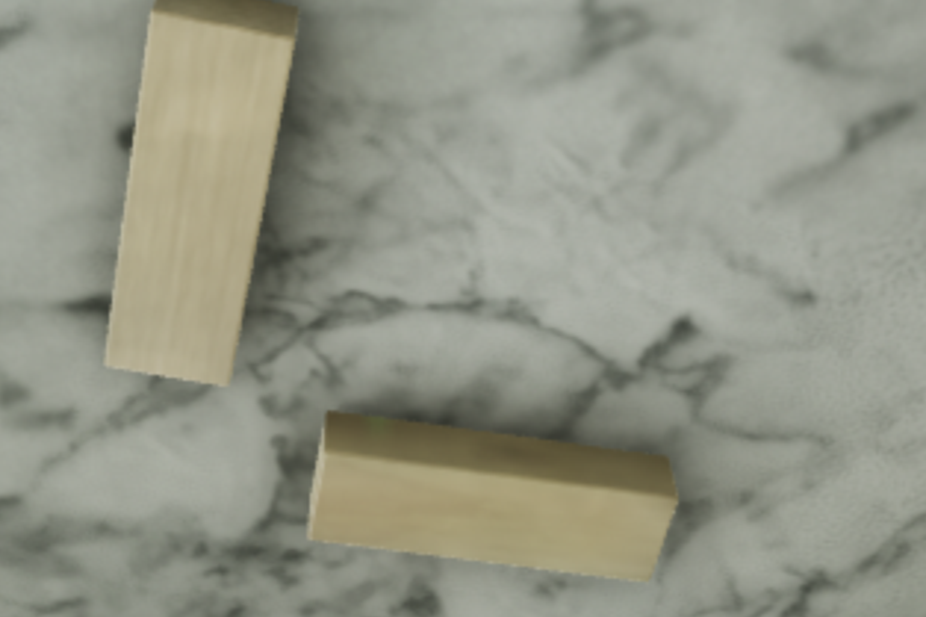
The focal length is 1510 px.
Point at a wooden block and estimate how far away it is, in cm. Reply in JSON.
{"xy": [175, 216], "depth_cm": 27.8}
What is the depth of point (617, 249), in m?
0.302
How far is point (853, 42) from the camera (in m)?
0.279
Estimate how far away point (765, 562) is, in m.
0.348
